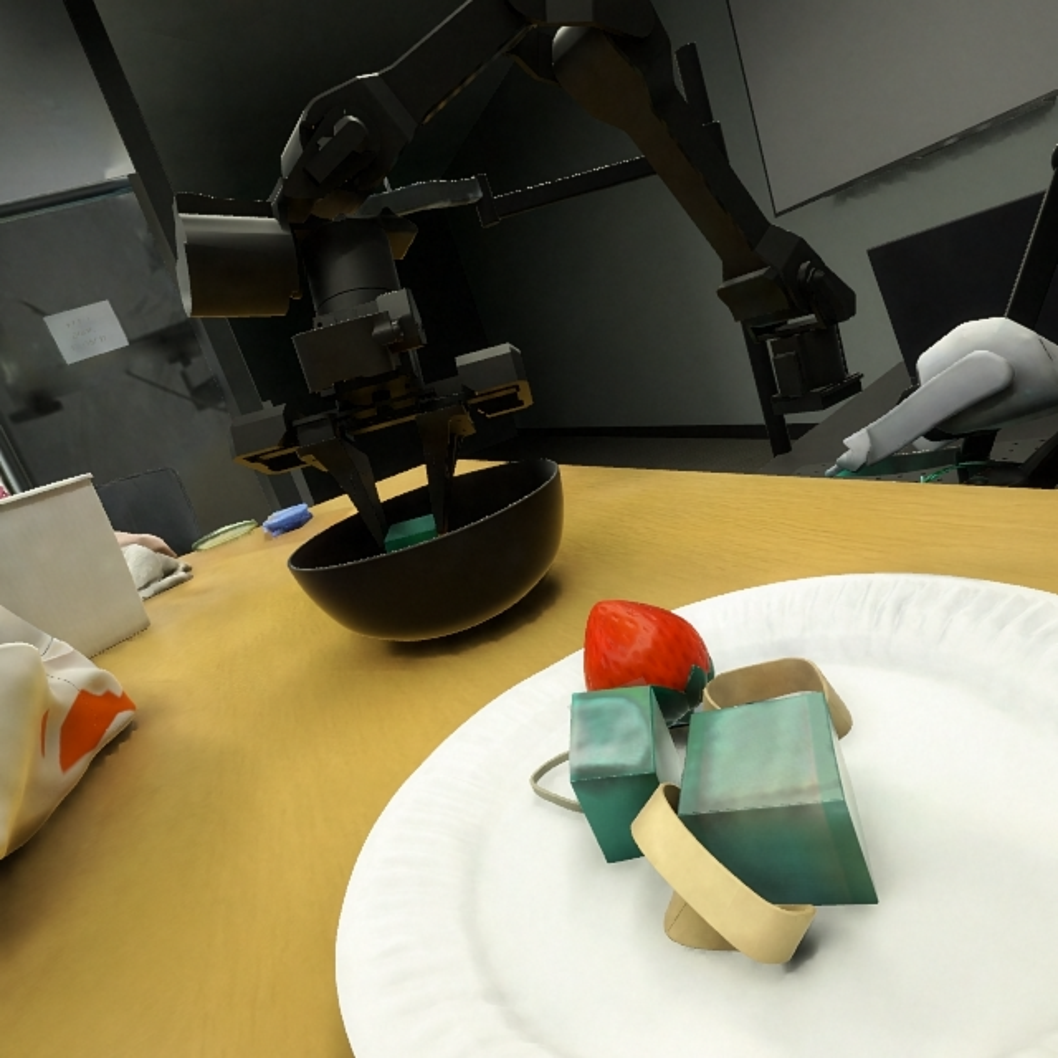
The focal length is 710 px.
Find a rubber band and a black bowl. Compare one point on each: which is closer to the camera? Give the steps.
Rubber band: pixel (690, 915), depth: about 16.1 cm
Black bowl: pixel (430, 586), depth: about 35.6 cm
Compare the depths: 16.1 < 35.6
Closer: rubber band
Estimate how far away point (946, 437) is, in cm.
56.4
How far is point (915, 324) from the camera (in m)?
1.218
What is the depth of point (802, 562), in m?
0.346
